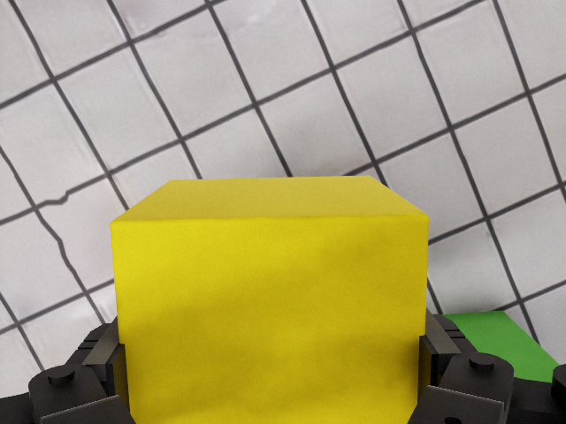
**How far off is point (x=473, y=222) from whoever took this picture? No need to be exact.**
The distance from the camera to point (x=473, y=222) is 0.26 m.

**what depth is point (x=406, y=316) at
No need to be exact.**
The estimated depth of point (x=406, y=316) from the camera is 0.12 m.

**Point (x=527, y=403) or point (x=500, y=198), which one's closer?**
Comparing point (x=500, y=198) with point (x=527, y=403), the nearer to the camera is point (x=527, y=403).

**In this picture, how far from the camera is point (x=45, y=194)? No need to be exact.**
The z-distance from the camera to point (x=45, y=194) is 0.25 m.

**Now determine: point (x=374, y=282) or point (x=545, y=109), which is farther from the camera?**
When point (x=374, y=282) and point (x=545, y=109) are compared by camera distance, the farther is point (x=545, y=109).

